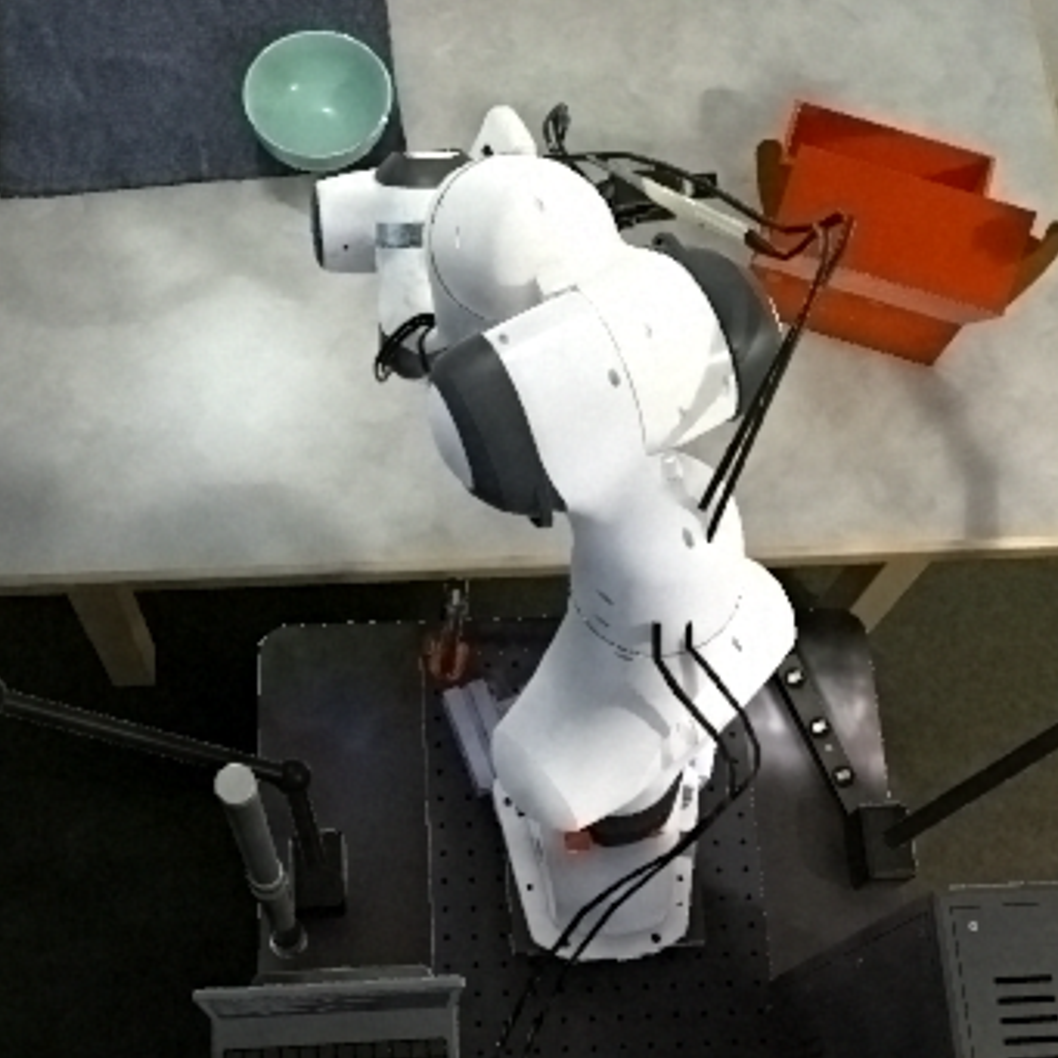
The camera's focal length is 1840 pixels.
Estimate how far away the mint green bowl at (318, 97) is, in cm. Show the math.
Real size ~ 15.0 cm
Edge pixels: (245, 100), (390, 100)
Size in the image = 390 - 245 = 145 px
Distance = focal length * real size / size in the image = 1840 * 15.0 / 145 = 190.3 cm
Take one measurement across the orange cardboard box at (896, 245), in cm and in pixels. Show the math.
Real size ~ 21.9 cm
Edge pixels: (867, 347), (928, 140)
Size in the image = sqrt((928 - 867)**2 + (347 - 140)**2) = 216 px
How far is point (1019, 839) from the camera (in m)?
2.462
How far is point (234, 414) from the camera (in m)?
1.820
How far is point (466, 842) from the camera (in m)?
1.675
